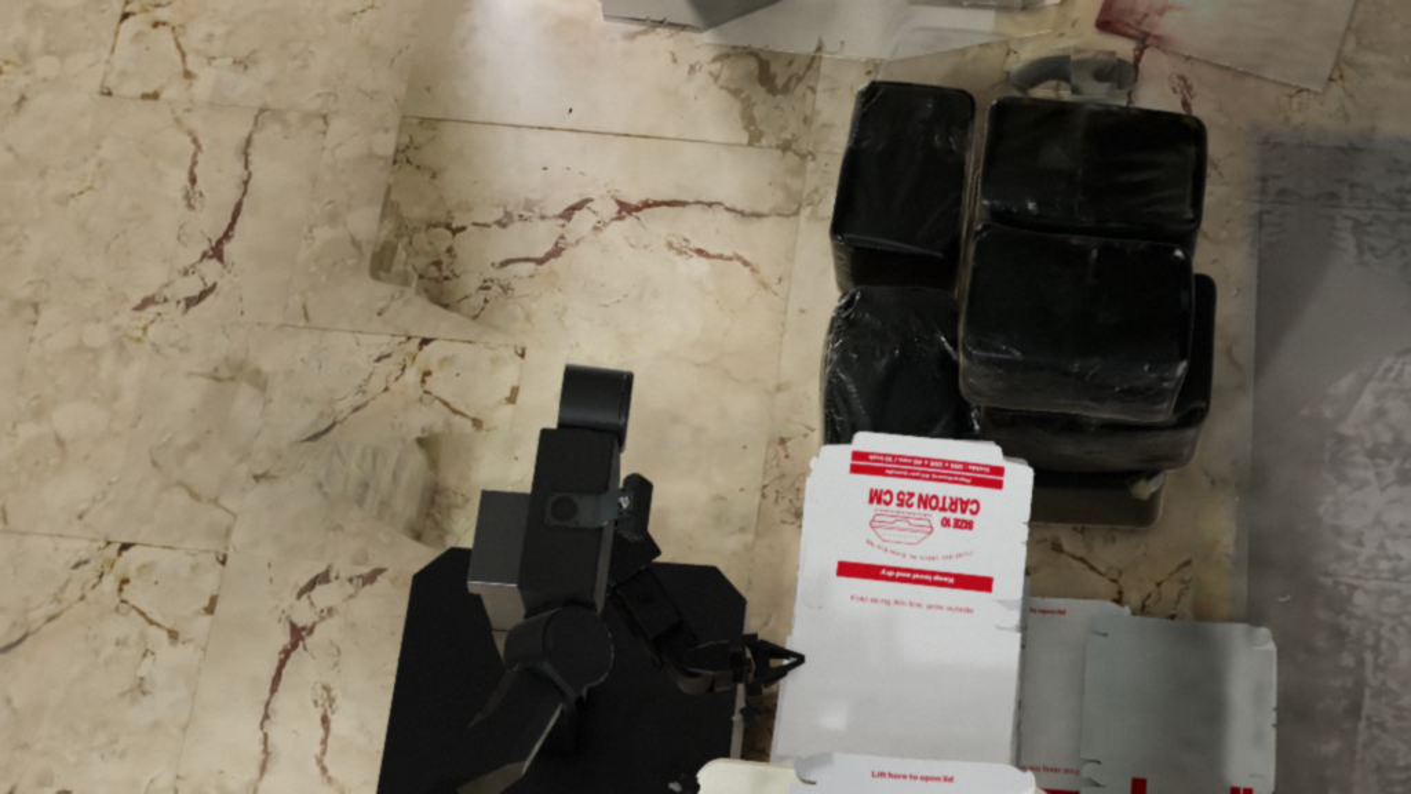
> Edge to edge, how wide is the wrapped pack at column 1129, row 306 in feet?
1.3
